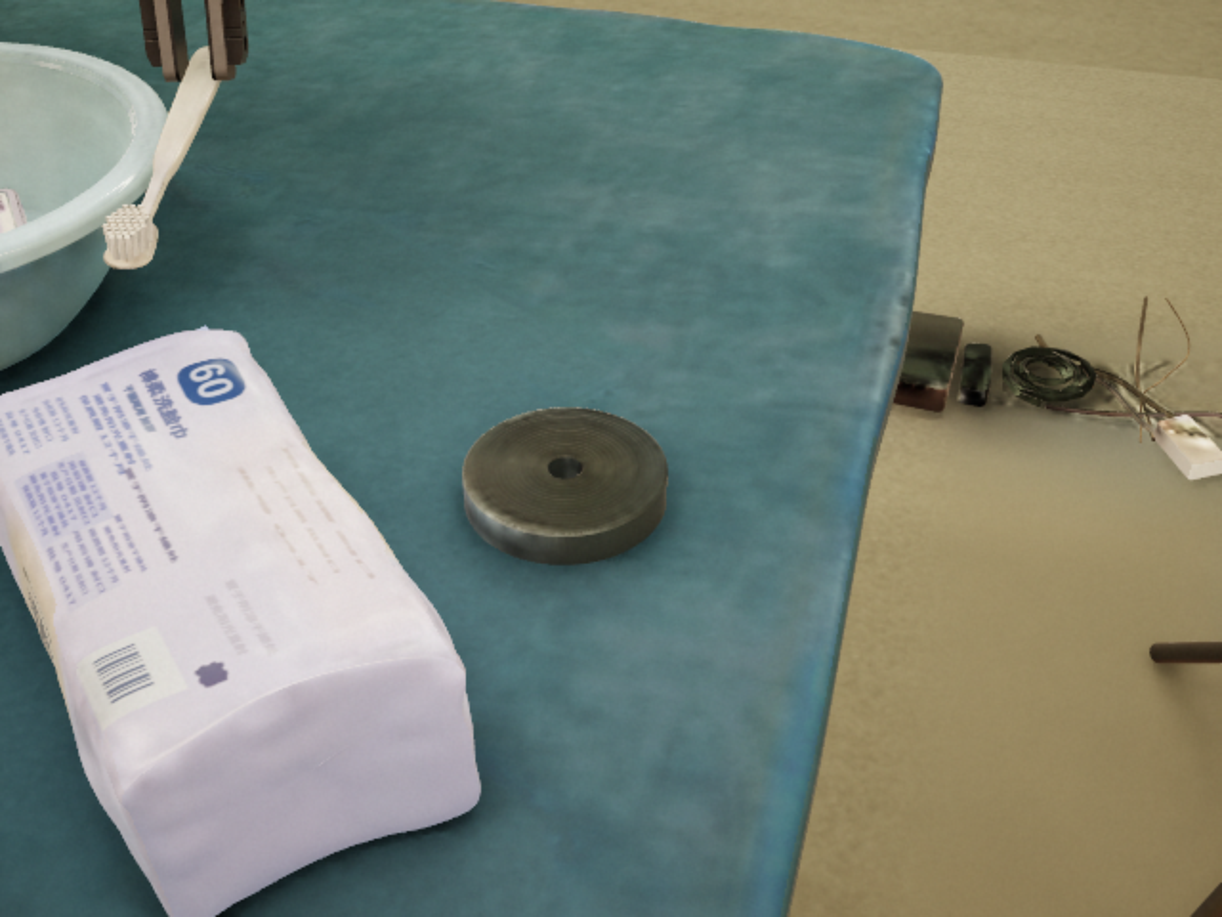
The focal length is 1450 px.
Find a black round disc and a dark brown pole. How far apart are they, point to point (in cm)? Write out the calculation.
Black round disc: at (566, 457), depth ≈ 62.2 cm
Dark brown pole: at (1198, 652), depth ≈ 149.0 cm
Gap across the image ≈ 65.4 cm
Depth gap = 149.0 - 62.2 = 86.8 cm
Total distance = sqrt(gap across the image^2 + depth gap^2) = sqrt(65.4^2 + 86.8^2) = 108.7 cm
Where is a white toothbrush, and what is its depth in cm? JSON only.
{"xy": [189, 107], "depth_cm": 59.8}
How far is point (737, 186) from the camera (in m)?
0.849
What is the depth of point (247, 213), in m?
0.823
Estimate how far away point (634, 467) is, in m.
0.615
